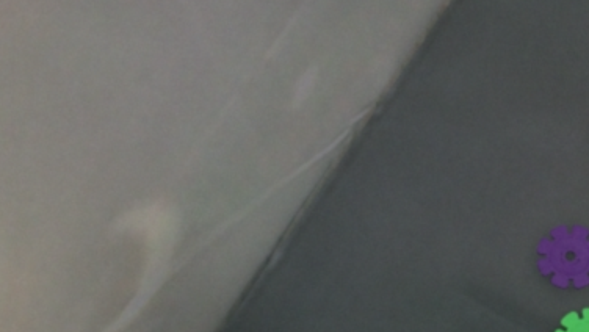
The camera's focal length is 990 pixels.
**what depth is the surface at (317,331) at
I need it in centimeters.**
roughly 47.8 cm

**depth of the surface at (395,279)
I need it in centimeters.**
roughly 47.9 cm

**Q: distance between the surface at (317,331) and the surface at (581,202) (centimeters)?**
roughly 14.3 cm

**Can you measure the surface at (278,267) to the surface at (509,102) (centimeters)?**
roughly 14.5 cm

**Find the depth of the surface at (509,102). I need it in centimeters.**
roughly 50.3 cm

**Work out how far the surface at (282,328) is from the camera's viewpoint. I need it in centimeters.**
roughly 48.3 cm

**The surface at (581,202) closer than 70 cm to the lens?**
yes

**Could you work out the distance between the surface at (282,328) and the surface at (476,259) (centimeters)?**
roughly 10.0 cm

